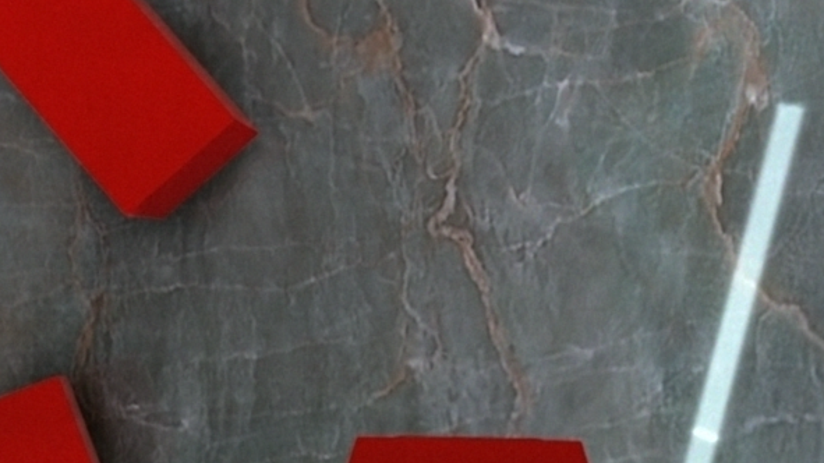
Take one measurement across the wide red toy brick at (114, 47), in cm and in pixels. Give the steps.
Actual span: about 3.3 cm
Edge pixels: (39, 112), (155, 12)
Span in the image = sqrt((155 - 39)^2 + (112 - 12)^2) = 153 px
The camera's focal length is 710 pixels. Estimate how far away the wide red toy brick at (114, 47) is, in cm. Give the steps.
Distance = focal length * actual span / span in the image = 710 * 3.3 / 153 = 15.3 cm
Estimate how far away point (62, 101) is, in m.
0.153
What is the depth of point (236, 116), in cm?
15.7
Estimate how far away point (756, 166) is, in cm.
17.2
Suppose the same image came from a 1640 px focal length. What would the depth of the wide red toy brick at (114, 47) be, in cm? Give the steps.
Distance = focal length * actual span / span in the image = 1640 * 3.3 / 153 = 35.4 cm
